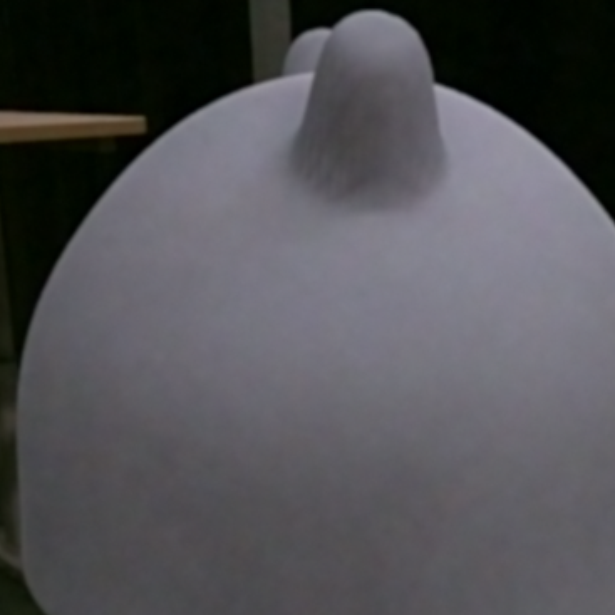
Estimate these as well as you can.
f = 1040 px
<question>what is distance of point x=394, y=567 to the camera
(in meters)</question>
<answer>about 0.099 meters</answer>
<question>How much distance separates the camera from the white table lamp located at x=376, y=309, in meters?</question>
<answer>about 0.101 meters</answer>
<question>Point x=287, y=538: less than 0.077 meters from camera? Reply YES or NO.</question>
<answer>NO</answer>
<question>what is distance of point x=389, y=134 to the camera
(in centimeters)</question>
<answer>about 10.3 centimeters</answer>
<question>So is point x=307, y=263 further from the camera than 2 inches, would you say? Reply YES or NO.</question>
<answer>YES</answer>
